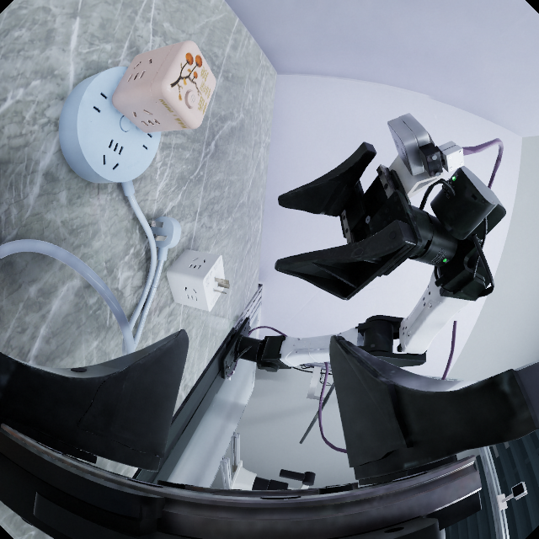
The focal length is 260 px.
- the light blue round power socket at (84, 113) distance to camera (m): 0.120
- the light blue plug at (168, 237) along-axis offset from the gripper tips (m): 0.144
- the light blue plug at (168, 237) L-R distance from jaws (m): 0.105 left
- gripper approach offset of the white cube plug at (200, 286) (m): 0.143
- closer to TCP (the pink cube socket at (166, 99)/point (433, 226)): pink cube socket at (166, 99)
